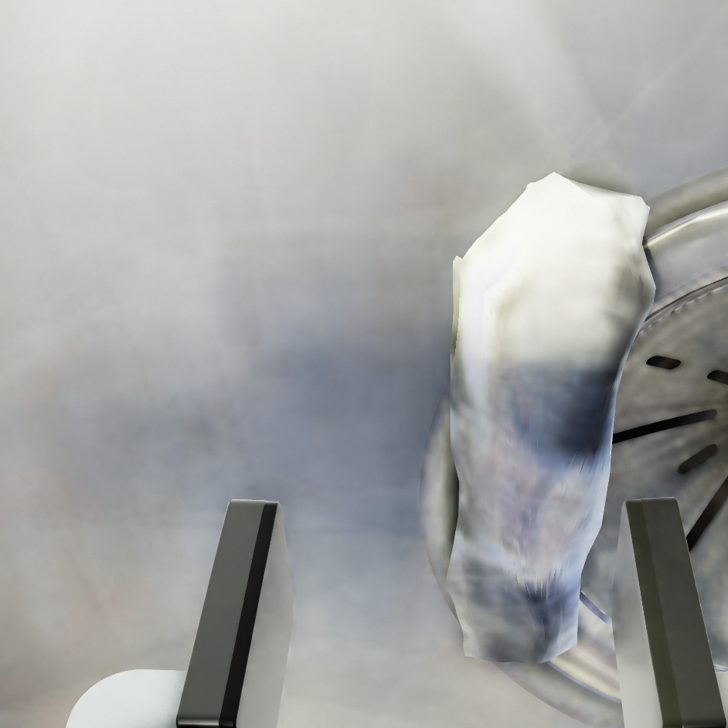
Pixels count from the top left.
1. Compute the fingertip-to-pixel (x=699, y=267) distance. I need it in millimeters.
Distance is 51 millimeters.
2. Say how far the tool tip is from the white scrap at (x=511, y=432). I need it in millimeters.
20 millimeters away.
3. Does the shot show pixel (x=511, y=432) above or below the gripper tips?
Pixel (x=511, y=432) appears above the gripper tips in the shot.
